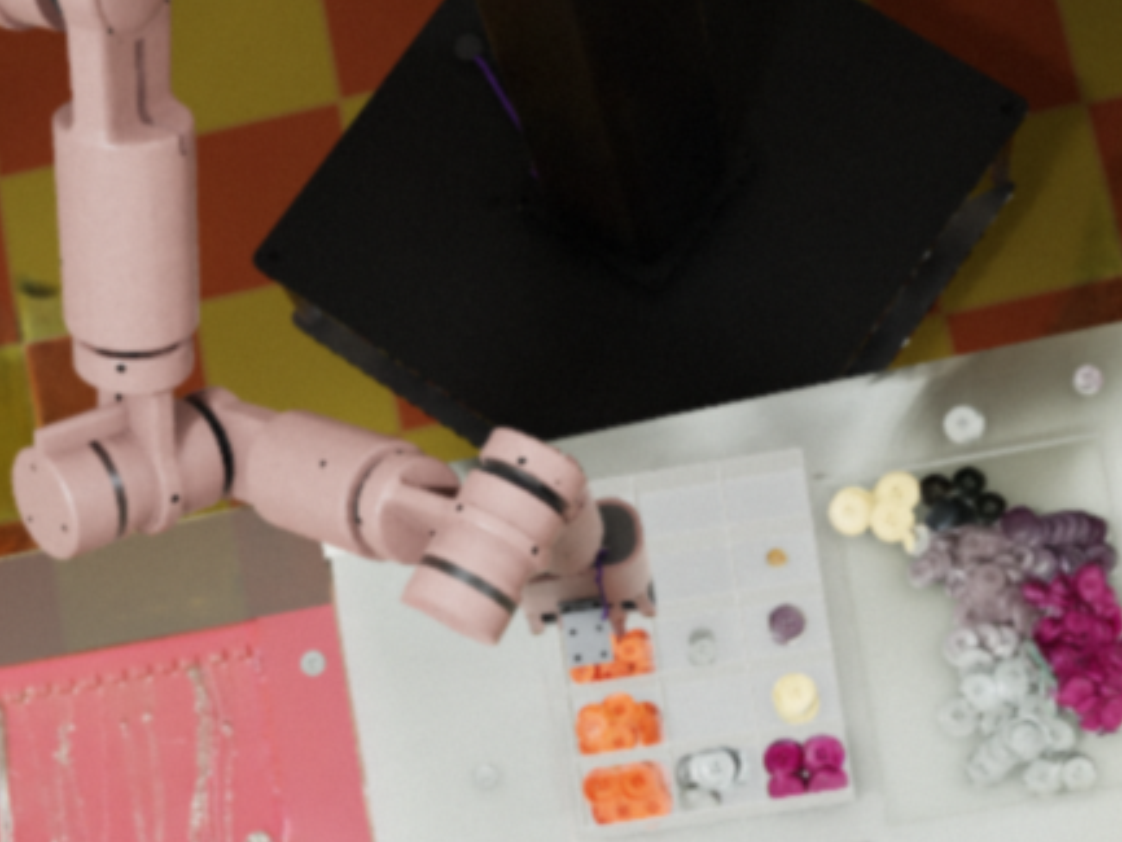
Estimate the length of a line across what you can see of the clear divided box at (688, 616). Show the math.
Physical size ≈ 24.8 cm
Opposite edges: (666, 469), (719, 821)
Size in pixels = √((719 − 666)² + (821 − 469)²) = 356 px
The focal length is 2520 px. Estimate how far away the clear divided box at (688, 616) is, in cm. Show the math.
Depth = focal length × physical size / size in pixels = 2520 × 24.8 / 356 = 175.6 cm
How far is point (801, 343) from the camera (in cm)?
246.8
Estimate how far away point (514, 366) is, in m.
2.494
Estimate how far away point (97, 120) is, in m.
1.284
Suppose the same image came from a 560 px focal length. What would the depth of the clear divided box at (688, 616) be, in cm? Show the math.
Depth = focal length × physical size / size in pixels = 560 × 24.8 / 356 = 39.0 cm
